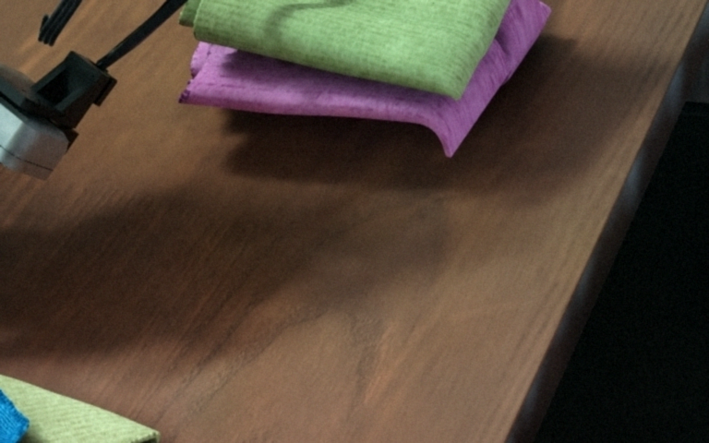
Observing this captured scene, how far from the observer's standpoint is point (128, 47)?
115.0cm

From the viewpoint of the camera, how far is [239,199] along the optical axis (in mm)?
1210

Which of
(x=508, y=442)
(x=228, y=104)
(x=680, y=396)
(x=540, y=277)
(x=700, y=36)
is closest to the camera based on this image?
(x=508, y=442)

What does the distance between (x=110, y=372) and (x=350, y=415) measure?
0.381 ft

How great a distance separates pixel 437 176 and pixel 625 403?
0.991 metres

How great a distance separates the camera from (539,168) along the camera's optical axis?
3.947ft

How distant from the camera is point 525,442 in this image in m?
1.083

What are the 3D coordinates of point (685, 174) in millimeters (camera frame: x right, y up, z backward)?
(320, 45, -2412)

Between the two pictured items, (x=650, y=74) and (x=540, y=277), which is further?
(x=650, y=74)

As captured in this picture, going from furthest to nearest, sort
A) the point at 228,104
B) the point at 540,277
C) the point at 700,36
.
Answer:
1. the point at 700,36
2. the point at 228,104
3. the point at 540,277

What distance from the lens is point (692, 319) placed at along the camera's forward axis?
2.241m

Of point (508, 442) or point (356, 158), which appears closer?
point (508, 442)

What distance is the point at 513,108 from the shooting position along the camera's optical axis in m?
1.245

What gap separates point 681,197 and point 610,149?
1.190 meters

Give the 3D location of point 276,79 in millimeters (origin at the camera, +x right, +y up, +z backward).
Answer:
(-38, 69, -1208)

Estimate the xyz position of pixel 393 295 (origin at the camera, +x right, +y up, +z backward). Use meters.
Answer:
(0.018, -0.034, -1.138)

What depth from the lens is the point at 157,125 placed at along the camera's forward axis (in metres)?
1.269

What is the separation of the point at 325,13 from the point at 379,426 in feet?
0.740

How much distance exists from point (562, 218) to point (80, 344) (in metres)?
0.232

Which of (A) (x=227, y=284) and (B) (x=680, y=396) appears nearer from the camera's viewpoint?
(A) (x=227, y=284)

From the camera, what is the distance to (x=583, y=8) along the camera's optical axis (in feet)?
4.297

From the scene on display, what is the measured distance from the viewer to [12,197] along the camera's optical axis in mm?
1232

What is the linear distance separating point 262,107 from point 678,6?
0.790 feet
